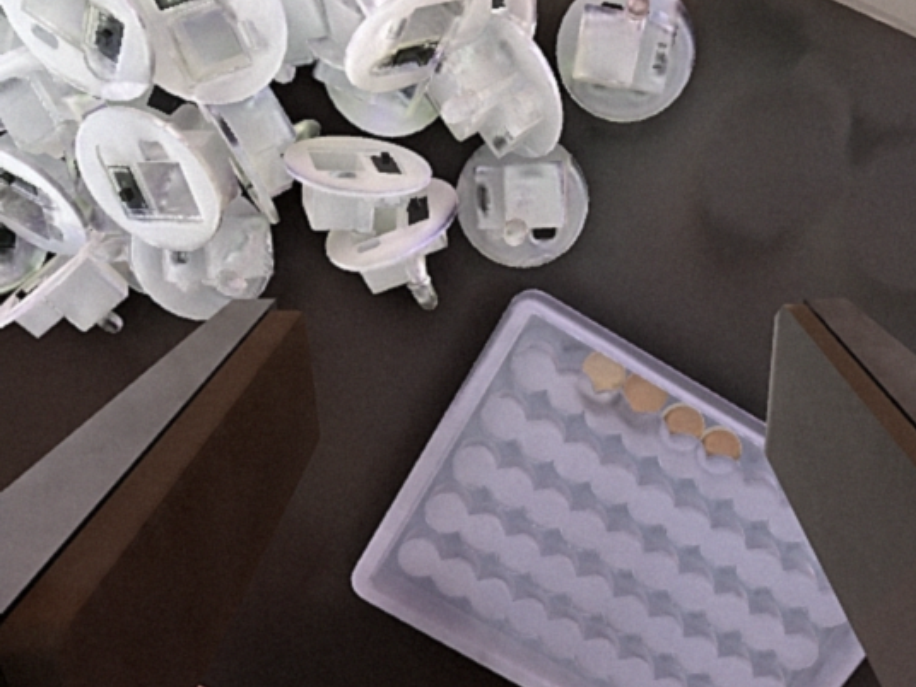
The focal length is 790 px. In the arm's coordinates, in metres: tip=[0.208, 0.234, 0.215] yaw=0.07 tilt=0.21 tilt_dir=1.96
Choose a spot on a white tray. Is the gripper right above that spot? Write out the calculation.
White tray: at (593, 621)
Going straight down, the gripper lands at: (571, 251)
Error right in the image ~ 0.007 m
Error up in the image ~ -0.104 m
Image right, in the arm's axes = (cos(yaw), sin(yaw)) = (cos(0.07), sin(0.07)) = (0.998, 0.070)
Image up, in the arm's axes = (-sin(yaw), cos(yaw)) = (-0.070, 0.998)
Move = error right * image right + error up * image up = 0.007 * (0.998, 0.070) + (-0.104) * (-0.070, 0.998) = (0.014, -0.103) m
Target = tip + move = (0.208, 0.234) + (0.014, -0.103) = (0.222, 0.131) m
Distance to move = sqrt(0.014**2 + (-0.103)**2) = 0.104 m
Lined up (within 0.02 m)? 0.104 >= 0.02, so no
